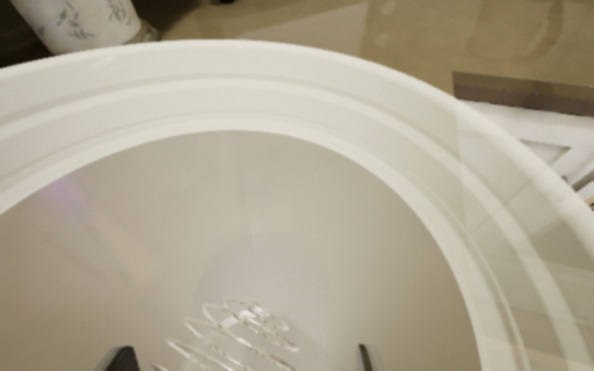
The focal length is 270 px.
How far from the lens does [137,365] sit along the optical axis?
0.297ft

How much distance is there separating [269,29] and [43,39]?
0.310 meters

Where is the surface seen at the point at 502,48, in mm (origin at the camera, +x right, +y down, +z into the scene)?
(299, -199, 389)

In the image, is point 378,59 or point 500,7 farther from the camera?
point 500,7

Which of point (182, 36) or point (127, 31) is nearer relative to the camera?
point (127, 31)

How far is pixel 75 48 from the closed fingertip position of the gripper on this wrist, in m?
0.445

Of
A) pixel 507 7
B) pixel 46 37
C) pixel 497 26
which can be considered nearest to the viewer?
pixel 46 37

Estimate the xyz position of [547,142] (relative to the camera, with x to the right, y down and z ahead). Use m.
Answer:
(0.389, -0.068, 0.417)

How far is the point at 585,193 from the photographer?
497mm

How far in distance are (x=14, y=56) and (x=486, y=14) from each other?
2.451 feet

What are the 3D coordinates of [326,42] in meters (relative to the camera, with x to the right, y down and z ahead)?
(0.045, -0.220, 0.412)

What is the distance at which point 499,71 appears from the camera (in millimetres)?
356

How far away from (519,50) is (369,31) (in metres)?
0.214

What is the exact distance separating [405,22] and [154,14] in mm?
442

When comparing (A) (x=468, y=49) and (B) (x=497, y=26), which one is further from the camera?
(B) (x=497, y=26)

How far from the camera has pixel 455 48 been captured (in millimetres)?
393

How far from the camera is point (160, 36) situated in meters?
0.430

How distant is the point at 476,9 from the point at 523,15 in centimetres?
7.3

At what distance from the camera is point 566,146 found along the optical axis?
1.387 ft

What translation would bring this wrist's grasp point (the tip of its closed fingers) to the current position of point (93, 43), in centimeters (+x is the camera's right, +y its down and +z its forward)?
(-25.4, -24.6, 25.8)

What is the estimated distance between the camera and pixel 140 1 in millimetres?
524

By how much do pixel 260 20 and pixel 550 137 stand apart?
0.500m

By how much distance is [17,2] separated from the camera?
316 millimetres

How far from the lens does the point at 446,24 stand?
1.428ft

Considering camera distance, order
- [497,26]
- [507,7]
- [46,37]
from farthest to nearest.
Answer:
[507,7] → [497,26] → [46,37]

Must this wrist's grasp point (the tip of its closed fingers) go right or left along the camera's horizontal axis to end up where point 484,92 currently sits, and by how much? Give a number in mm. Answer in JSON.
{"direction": "right", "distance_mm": 277}
